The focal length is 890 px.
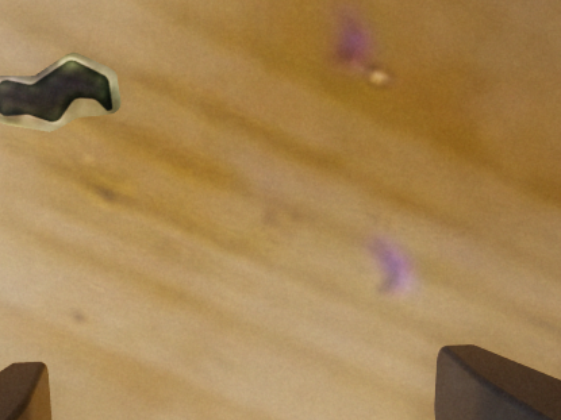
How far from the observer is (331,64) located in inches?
5.60

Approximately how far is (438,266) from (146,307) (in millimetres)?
50

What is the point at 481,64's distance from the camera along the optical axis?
0.142m

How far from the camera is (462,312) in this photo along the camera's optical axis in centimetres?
15.4

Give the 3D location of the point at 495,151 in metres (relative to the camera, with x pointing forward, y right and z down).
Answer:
(0.146, 0.034, -0.009)

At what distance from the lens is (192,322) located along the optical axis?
0.507ft

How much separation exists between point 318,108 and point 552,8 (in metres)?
0.039

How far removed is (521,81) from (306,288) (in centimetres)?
4.8

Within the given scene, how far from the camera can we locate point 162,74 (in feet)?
0.468

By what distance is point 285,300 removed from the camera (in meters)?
0.153

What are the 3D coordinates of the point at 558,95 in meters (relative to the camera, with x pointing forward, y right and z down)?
(0.144, 0.043, -0.018)

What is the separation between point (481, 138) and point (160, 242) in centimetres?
5.5

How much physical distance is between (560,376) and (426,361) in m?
0.022

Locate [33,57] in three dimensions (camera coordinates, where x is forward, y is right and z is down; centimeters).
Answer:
(14.2, -4.0, -2.5)

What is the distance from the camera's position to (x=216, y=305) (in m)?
0.154

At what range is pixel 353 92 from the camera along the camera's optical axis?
143 mm

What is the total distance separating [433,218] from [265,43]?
0.130 ft

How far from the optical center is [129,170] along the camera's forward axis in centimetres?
14.7
